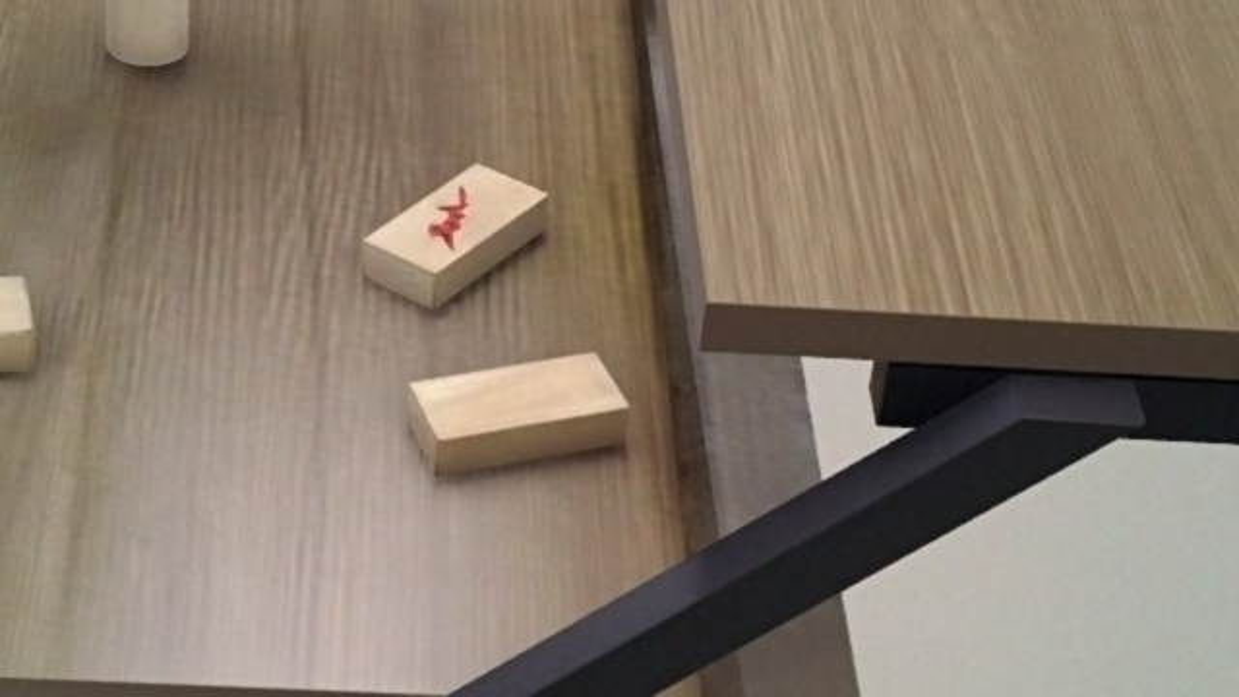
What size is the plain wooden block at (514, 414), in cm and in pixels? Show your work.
Physical size ≈ 6.4 cm
Endpoints: (414, 431), (623, 396)
Apparent size = √((623 − 414)² + (431 − 396)²) = 212 px
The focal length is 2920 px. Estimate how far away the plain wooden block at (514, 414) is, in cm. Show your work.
Depth = focal length × physical size ÷ apparent size = 2920 × 6.4 ÷ 212 = 88.2 cm
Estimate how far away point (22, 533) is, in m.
0.825
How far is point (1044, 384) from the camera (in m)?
0.727
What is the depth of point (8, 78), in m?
1.023
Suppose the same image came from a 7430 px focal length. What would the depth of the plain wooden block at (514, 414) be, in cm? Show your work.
Depth = focal length × physical size ÷ apparent size = 7430 × 6.4 ÷ 212 = 224.3 cm
